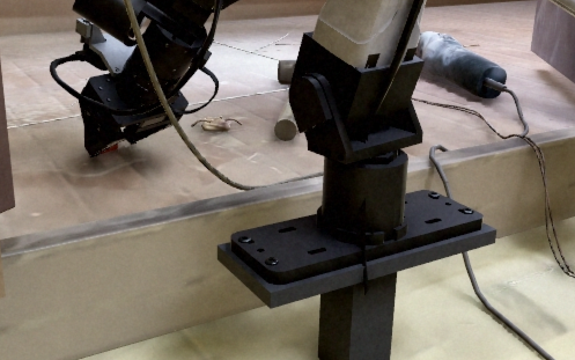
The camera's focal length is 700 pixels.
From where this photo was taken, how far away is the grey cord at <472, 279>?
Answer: Around 0.700 m.
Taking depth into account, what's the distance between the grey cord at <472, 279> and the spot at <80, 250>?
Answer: Around 0.378 m.
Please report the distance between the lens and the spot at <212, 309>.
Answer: Around 0.645 m.
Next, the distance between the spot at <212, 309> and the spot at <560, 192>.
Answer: Around 0.473 m.
